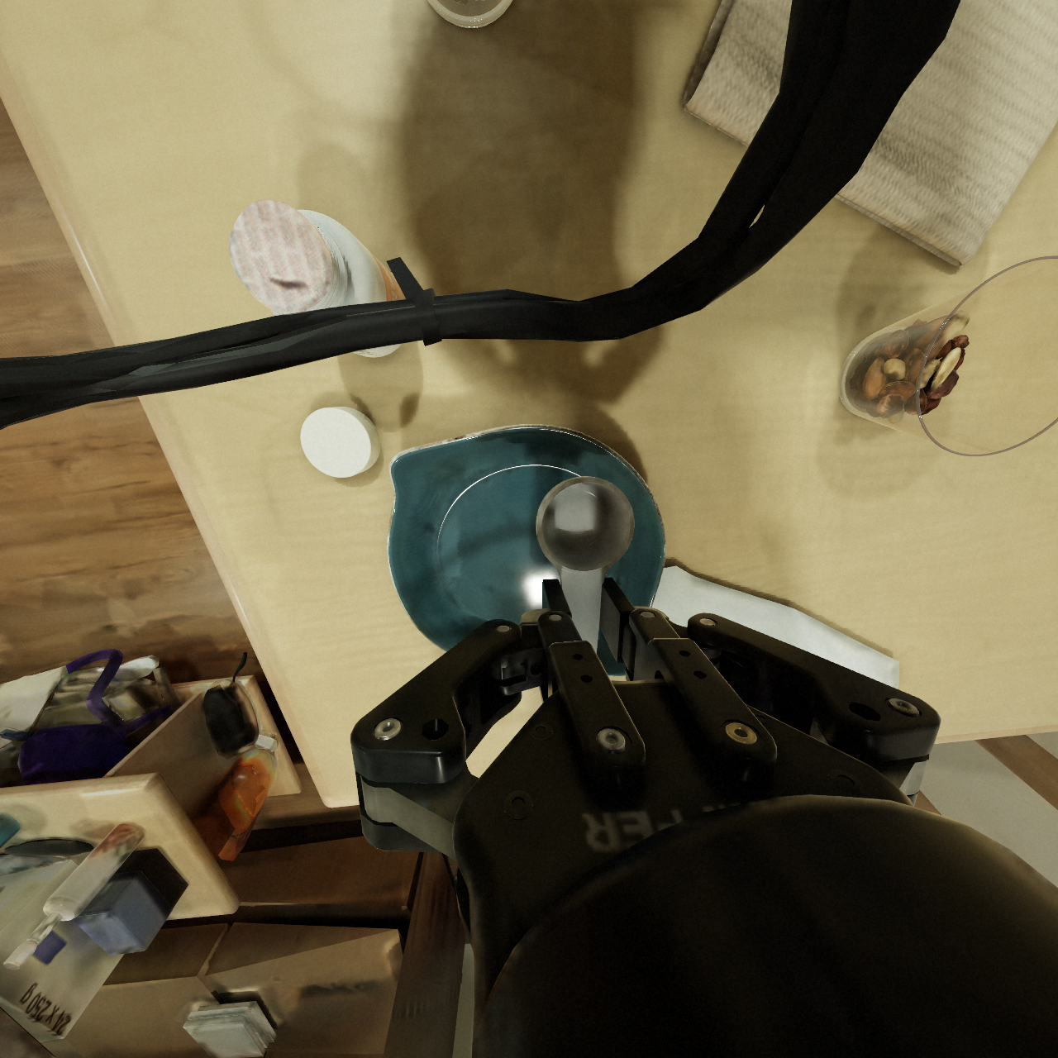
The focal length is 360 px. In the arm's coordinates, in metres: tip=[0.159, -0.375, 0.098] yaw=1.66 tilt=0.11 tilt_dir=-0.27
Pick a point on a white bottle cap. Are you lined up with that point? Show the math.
White bottle cap: at (336, 444)
Where the gripper would land: (557, 529)
Offset right in the image: about -0.142 m
Offset up in the image: about 0.062 m
Image right, in the arm's axes = (cos(yaw), sin(yaw)) = (cos(1.66), sin(1.66)) = (-0.089, 0.996)
Image up, in the arm's axes = (-sin(yaw), cos(yaw)) = (-0.996, -0.089)
Move = offset right * image right + offset up * image up = -0.142 * (-0.089, 0.996) + 0.062 * (-0.996, -0.089) = (-0.049, -0.147) m
Goal = tip + move = (0.159, -0.375) + (-0.049, -0.147) = (0.110, -0.522) m
Length of the move = sqrt((-0.049)^2 + (-0.147)^2) = 0.155 m
Lined up (within 0.02 m)? 0.155 >= 0.02, so no
